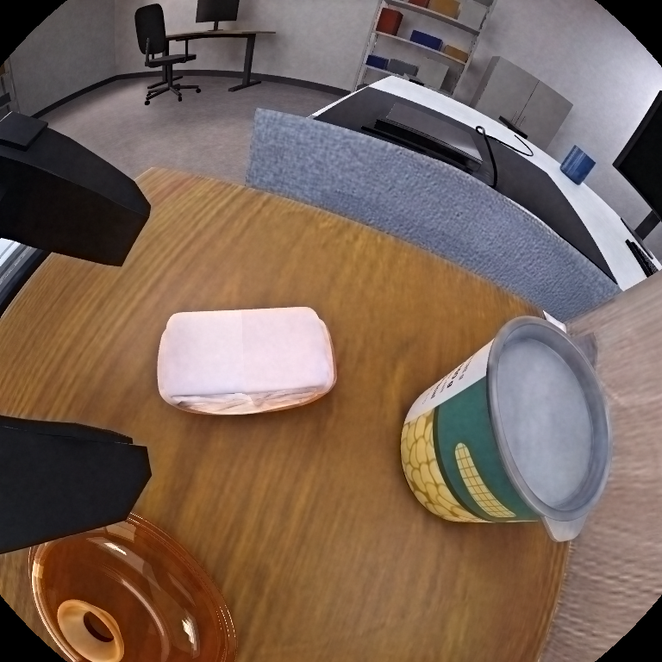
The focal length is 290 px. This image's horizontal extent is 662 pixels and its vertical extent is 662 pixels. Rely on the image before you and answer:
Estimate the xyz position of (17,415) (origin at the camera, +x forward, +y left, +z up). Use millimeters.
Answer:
(71, 140, -38)

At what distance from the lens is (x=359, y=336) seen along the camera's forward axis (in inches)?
5.17

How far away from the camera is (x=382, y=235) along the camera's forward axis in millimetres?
174

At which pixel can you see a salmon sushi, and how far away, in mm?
(291,355), 84 mm

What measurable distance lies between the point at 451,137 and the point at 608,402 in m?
0.30

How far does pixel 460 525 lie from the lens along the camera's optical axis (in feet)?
0.31

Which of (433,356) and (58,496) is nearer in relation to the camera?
(58,496)

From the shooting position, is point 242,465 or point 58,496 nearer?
point 58,496

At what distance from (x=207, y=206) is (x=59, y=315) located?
106mm

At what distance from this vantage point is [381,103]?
0.34m

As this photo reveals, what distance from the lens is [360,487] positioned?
0.318 ft

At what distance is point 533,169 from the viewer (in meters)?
0.38

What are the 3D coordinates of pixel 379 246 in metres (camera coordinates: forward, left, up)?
(0.167, -0.029, 0.050)

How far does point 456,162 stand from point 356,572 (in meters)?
0.33

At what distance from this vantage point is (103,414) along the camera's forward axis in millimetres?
87

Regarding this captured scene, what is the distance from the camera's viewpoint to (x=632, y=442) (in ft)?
0.28

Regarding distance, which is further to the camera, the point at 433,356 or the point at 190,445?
the point at 433,356

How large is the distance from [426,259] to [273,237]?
0.306 feet
